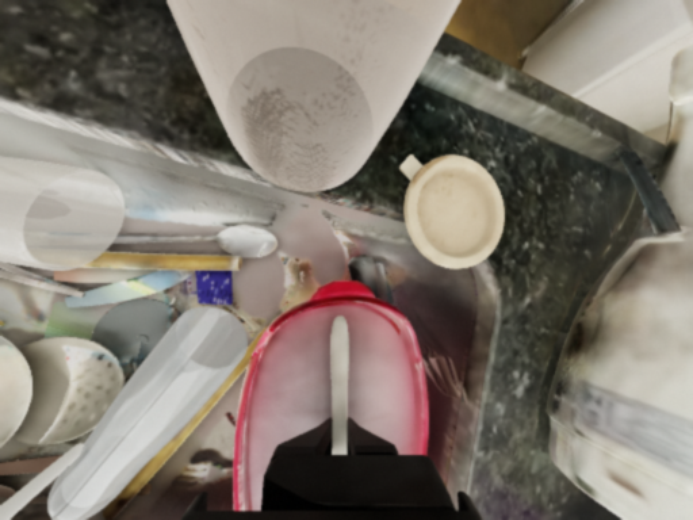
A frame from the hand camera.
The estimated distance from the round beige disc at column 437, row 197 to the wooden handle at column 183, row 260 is 24 cm.
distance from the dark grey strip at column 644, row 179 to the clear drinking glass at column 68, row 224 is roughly 48 cm
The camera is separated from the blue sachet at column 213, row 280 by 23 cm.
